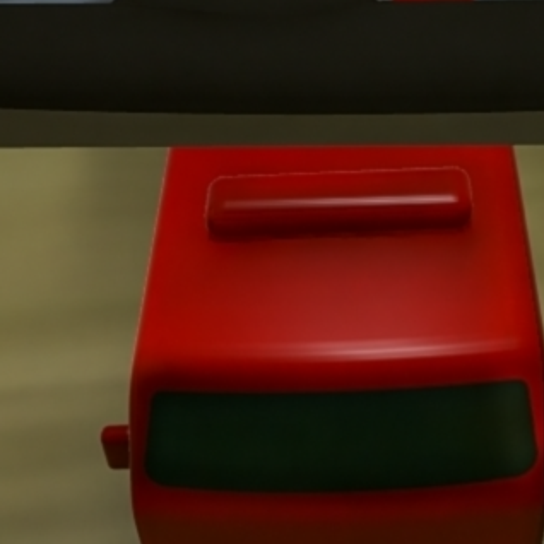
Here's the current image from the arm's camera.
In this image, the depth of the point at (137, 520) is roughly 10.4 cm.
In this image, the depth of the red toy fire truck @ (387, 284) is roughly 10.0 cm.
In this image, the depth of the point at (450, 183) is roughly 10.3 cm.
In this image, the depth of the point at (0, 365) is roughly 15.6 cm.
